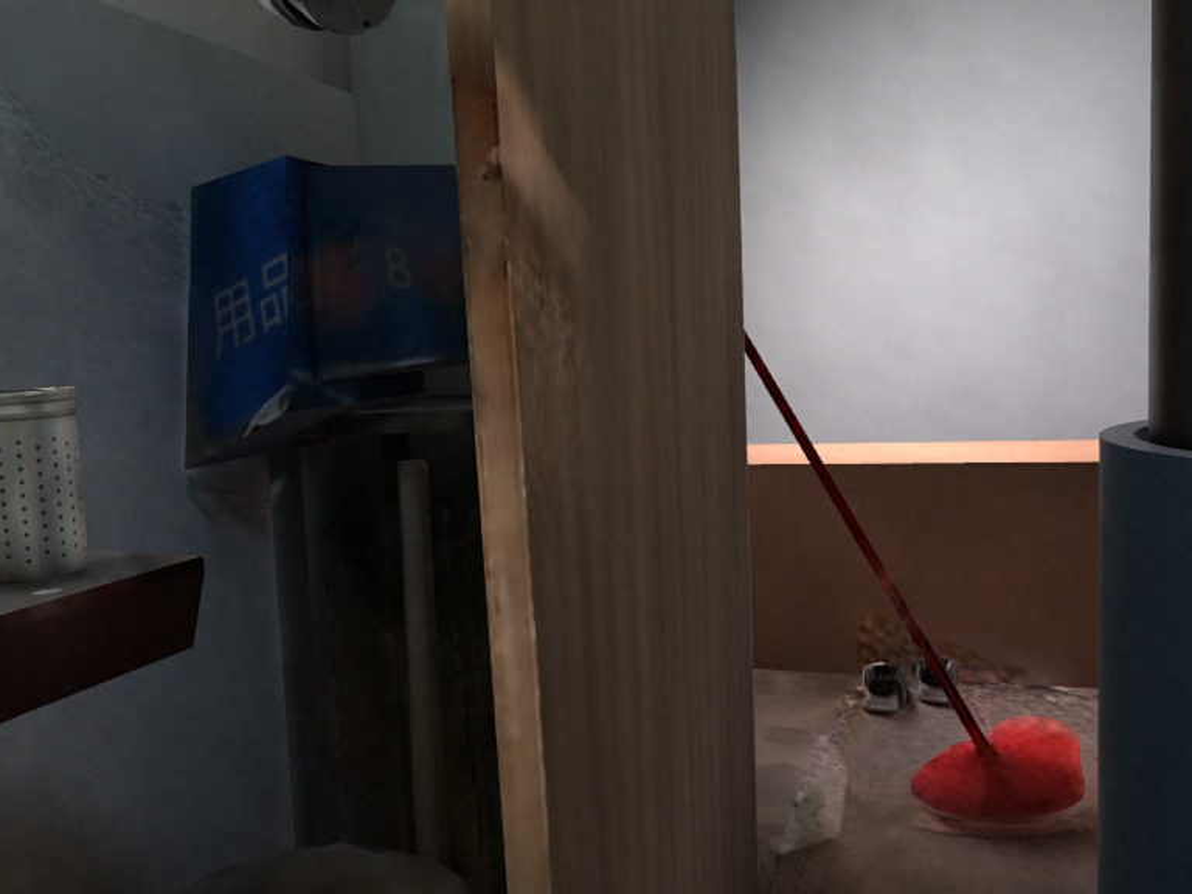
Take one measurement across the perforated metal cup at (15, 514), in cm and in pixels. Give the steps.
Actual size: about 5.4 cm
Edges: (6, 389), (21, 583)
Size in the image = sqrt((21 - 6)^2 + (583 - 389)^2) = 195 px
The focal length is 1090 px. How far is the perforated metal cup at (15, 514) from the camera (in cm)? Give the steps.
Distance from the camera = focal length * actual size / size in the image = 1090 * 5.4 / 195 = 30.2 cm
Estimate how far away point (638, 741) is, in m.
0.975
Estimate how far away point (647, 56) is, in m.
1.041
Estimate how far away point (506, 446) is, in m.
0.755
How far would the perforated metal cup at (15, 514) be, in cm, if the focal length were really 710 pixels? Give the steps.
Distance from the camera = focal length * actual size / size in the image = 710 * 5.4 / 195 = 19.7 cm
